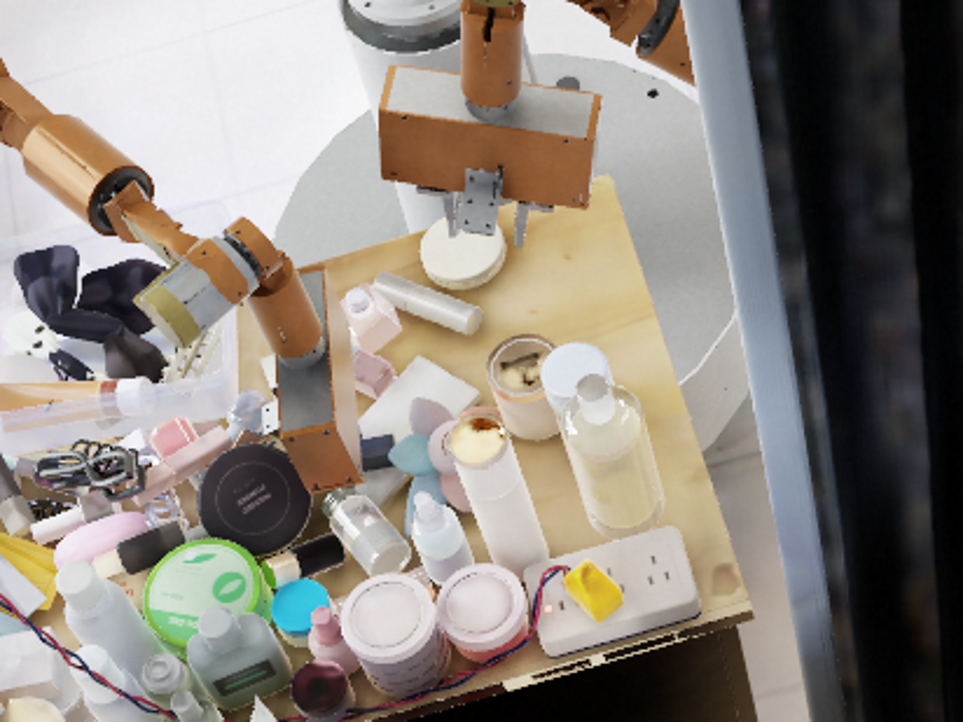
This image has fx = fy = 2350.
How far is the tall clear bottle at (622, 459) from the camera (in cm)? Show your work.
Physical size ≈ 6.1 cm
Opposite edges: (575, 472), (651, 452)
Apparent size = √((651 − 575)² + (472 − 452)²) = 79 px
Distance = focal length × physical size / apparent size = 2350 × 6.1 / 79 = 181.5 cm
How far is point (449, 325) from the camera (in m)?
1.997
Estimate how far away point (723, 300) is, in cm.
244.3
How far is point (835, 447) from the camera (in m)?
1.731
